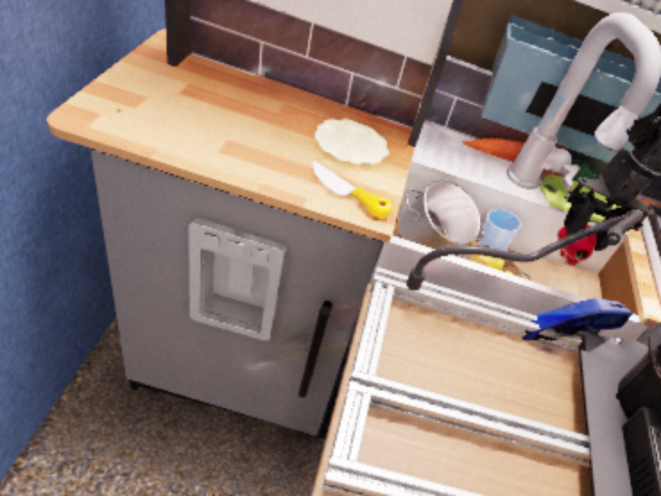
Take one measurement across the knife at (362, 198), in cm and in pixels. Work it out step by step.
True size ≈ 10.9 cm
Opposite edges: (313, 171), (390, 213)
Apparent size = √((390 − 313)² + (213 − 171)²) = 88 px
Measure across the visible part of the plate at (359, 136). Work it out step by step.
True size ≈ 9.3 cm
Opposite edges: (315, 133), (386, 149)
Apparent size = √((386 − 315)² + (149 − 133)²) = 73 px
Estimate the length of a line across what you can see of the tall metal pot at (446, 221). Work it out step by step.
True size ≈ 10.9 cm
Opposite edges: (399, 226), (476, 204)
Apparent size = √((476 − 399)² + (226 − 204)²) = 80 px
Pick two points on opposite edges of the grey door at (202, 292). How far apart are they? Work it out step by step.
True size ≈ 33.8 cm
Opposite edges: (107, 262), (349, 339)
Apparent size = √((349 − 107)² + (339 − 262)²) = 254 px
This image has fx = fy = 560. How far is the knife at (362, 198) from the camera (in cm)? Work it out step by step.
Distance = focal length × true size ÷ apparent size = 560 × 10.9 ÷ 88 = 69.4 cm
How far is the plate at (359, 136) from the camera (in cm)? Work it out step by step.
Distance = focal length × true size ÷ apparent size = 560 × 9.3 ÷ 73 = 71.3 cm
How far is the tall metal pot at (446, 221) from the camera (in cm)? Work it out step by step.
Distance = focal length × true size ÷ apparent size = 560 × 10.9 ÷ 80 = 76.3 cm
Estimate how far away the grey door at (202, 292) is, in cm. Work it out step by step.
Distance = focal length × true size ÷ apparent size = 560 × 33.8 ÷ 254 = 74.5 cm
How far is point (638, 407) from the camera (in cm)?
50.8
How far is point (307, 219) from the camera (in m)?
0.643
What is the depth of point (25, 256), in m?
0.699
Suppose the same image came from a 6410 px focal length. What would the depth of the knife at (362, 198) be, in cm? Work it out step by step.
Distance = focal length × true size ÷ apparent size = 6410 × 10.9 ÷ 88 = 794.0 cm
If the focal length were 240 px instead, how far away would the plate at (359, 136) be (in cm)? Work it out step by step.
Distance = focal length × true size ÷ apparent size = 240 × 9.3 ÷ 73 = 30.6 cm
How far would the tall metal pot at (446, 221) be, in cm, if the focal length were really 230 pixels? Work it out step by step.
Distance = focal length × true size ÷ apparent size = 230 × 10.9 ÷ 80 = 31.3 cm
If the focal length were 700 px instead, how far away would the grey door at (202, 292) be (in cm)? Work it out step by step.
Distance = focal length × true size ÷ apparent size = 700 × 33.8 ÷ 254 = 93.1 cm
